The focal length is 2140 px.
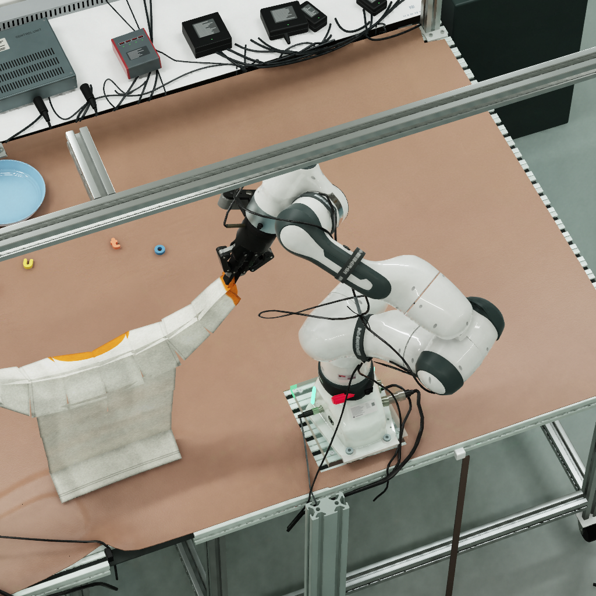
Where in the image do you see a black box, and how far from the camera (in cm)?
(197,30), 543.5 cm

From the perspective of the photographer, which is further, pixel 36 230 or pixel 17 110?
pixel 17 110

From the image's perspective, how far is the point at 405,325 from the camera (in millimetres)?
4390

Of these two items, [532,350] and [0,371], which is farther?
[532,350]

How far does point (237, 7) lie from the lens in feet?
18.18

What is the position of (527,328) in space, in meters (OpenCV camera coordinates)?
(0.527, 0.070, 4.925)

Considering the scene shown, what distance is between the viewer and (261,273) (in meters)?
5.02

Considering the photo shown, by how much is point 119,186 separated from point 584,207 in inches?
61.03

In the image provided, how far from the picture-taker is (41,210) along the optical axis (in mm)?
5123

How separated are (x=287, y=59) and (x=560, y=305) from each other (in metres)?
0.99

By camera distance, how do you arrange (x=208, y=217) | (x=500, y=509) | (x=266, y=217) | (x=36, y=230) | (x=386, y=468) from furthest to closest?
(x=500, y=509)
(x=208, y=217)
(x=386, y=468)
(x=266, y=217)
(x=36, y=230)

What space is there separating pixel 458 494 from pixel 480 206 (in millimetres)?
716

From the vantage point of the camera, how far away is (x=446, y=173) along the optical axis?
519.8cm

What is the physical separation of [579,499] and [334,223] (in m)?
1.48

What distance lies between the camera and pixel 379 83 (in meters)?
5.37

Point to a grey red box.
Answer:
(135, 42)

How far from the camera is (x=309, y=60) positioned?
213.11 inches

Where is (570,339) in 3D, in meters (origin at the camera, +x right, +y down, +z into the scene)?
(0.626, 0.094, 4.908)

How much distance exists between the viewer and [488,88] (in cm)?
383.1
